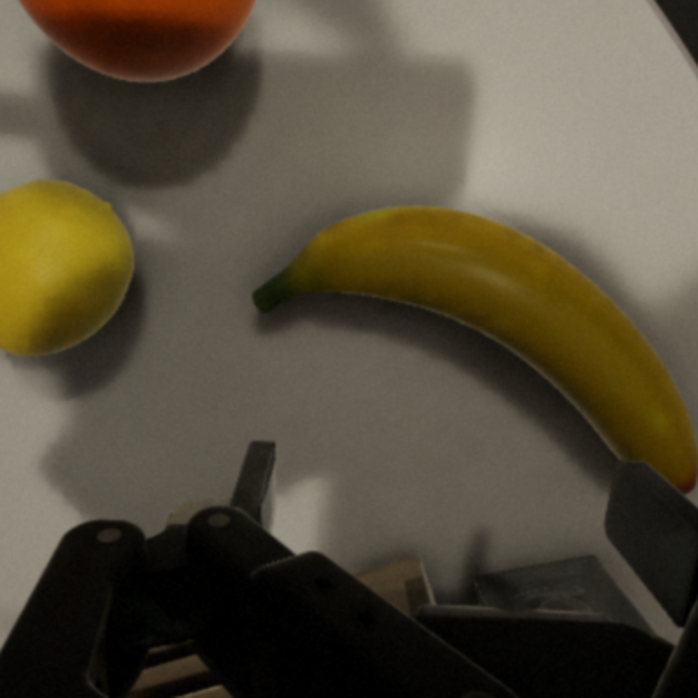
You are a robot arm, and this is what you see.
the yellow lemon at (37, 254) z-depth	7.0 in
distance camera to the surface at (455, 372)	9.8 in
measured depth of the yellow banana at (548, 289)	8.1 in
the surface at (368, 595) or the surface at (561, 60) nearer camera	the surface at (368, 595)
